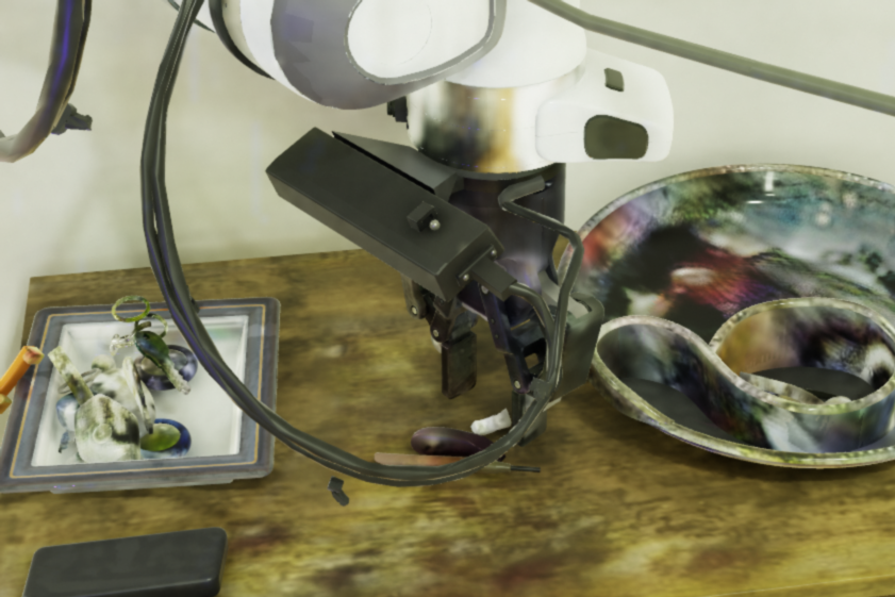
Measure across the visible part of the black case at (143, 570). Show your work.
True size ≈ 9.6 cm
Edges: (25, 584), (225, 561)
Apparent size = √((225 − 25)² + (584 − 561)²) = 201 px
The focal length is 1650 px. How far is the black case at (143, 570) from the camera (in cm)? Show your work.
Depth = focal length × true size / apparent size = 1650 × 9.6 / 201 = 78.8 cm
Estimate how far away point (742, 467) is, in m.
0.901
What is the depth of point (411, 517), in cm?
86.5
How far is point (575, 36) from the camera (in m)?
0.779
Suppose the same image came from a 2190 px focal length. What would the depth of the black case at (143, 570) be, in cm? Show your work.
Depth = focal length × true size / apparent size = 2190 × 9.6 / 201 = 104.6 cm
